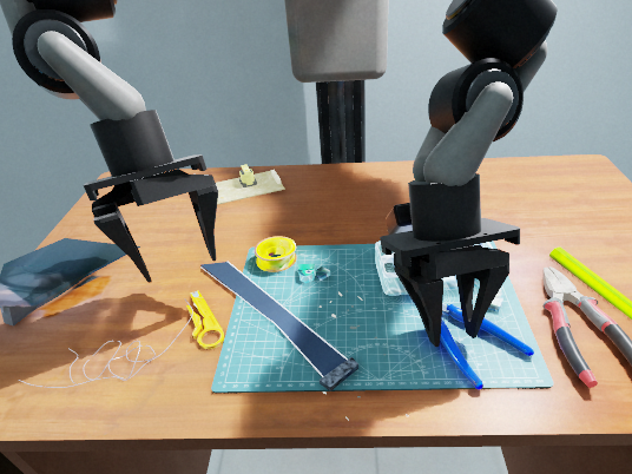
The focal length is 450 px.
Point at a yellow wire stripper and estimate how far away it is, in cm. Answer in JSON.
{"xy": [202, 304], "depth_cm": 48.3}
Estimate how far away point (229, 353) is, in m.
0.431
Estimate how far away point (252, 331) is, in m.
0.451
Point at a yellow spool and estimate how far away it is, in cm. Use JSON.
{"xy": [289, 258], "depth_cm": 52.2}
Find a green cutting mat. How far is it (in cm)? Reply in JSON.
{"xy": [395, 370], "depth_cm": 40.7}
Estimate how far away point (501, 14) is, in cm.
30.7
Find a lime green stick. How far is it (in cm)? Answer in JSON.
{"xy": [568, 262], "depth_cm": 50.3}
